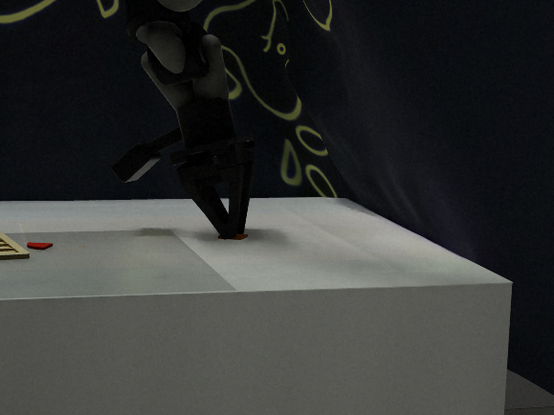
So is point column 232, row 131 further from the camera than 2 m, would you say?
no
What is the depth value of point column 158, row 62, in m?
1.39 m
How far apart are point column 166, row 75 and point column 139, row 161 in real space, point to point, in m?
0.10 m
